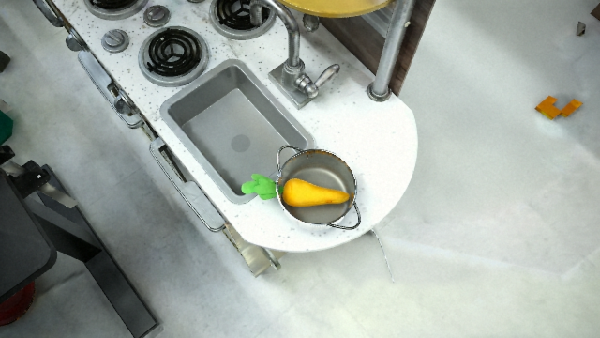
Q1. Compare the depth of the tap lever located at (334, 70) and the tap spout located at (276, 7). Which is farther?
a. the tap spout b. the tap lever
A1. b

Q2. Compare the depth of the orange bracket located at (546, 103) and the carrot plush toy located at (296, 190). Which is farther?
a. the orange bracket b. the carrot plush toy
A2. a

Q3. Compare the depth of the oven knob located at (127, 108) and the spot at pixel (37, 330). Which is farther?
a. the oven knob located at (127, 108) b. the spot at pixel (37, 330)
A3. b

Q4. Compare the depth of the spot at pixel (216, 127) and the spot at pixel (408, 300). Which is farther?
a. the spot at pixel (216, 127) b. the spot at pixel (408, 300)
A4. b

